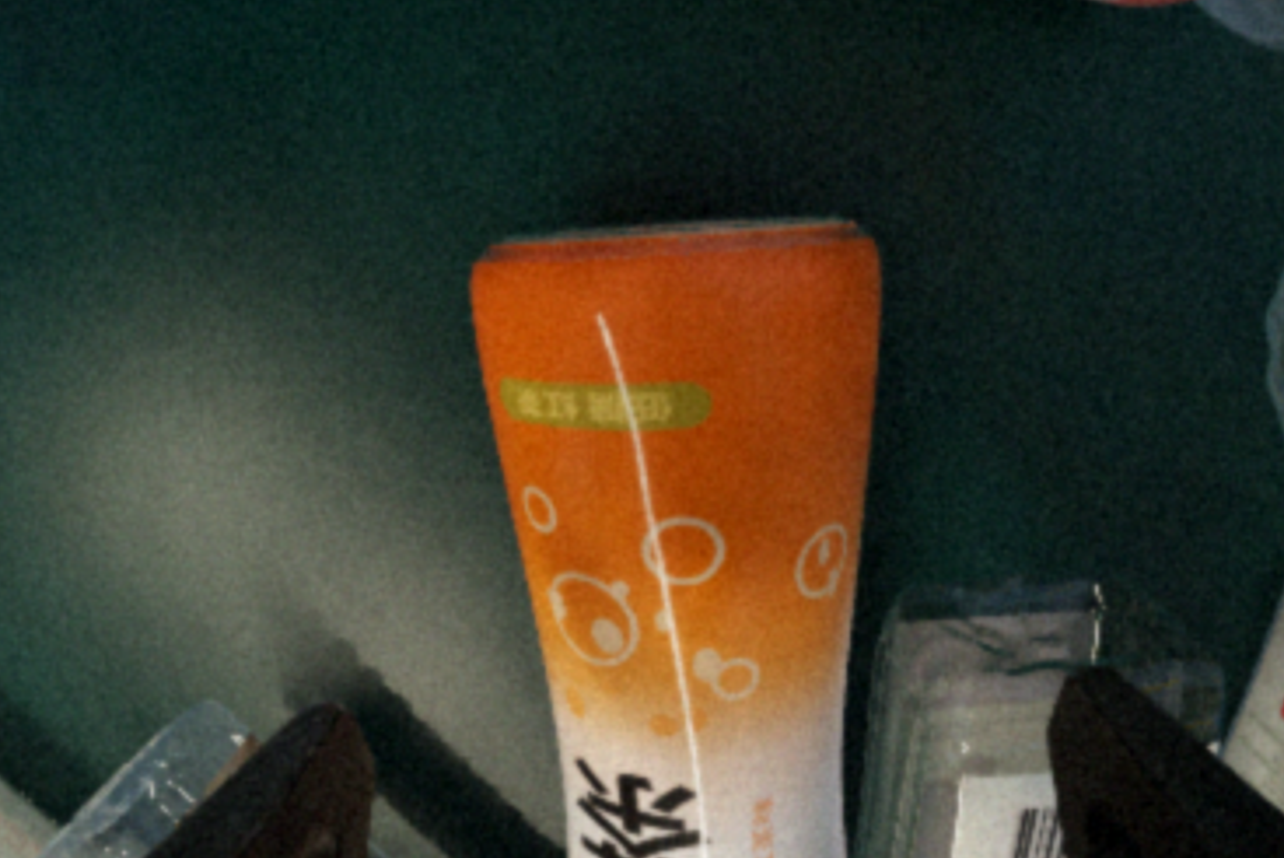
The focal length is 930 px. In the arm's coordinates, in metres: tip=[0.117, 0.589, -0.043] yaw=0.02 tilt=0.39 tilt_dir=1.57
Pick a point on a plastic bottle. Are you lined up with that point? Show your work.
Plastic bottle: pixel (701, 667)
Spot straight below the gripper: (711, 637)
Error right in the image ≈ -0.002 m
Error up in the image ≈ -0.005 m
Image right, in the arm's axes = (cos(yaw), sin(yaw)) = (cos(0.02), sin(0.02)) = (1.000, 0.020)
Image up, in the arm's axes = (-sin(yaw), cos(yaw)) = (-0.020, 1.000)
Move = error right × image right + error up × image up = -0.002 × (1.000, 0.020) + (-0.005) × (-0.020, 1.000) = (-0.002, -0.005) m
Goal = tip + move = (0.117, 0.589) + (-0.002, -0.005) = (0.115, 0.584) m
Distance to move = √((-0.002)² + (-0.005)²) = 0.005 m
Lined up (within 0.02 m)? 0.005 < 0.02, so yes
